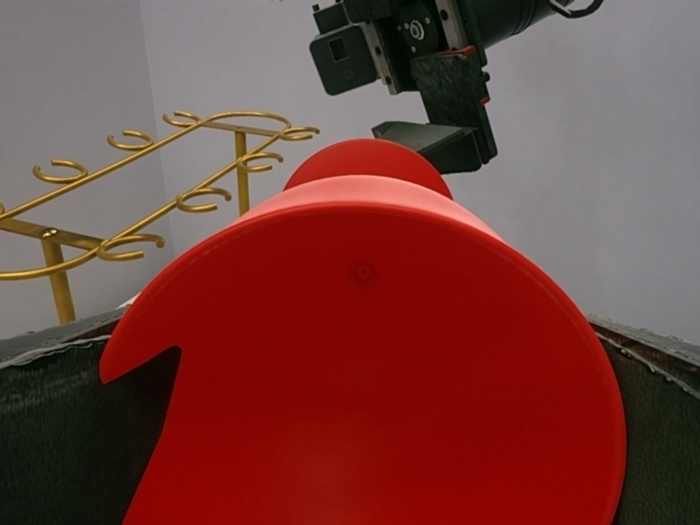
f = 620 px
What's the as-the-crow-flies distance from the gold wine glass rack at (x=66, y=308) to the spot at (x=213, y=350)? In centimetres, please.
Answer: 26.4 centimetres
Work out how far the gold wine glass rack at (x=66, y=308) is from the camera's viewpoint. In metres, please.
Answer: 0.375 metres
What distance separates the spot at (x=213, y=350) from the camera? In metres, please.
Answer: 0.150 metres
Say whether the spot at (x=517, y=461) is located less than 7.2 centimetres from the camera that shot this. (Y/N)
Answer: N
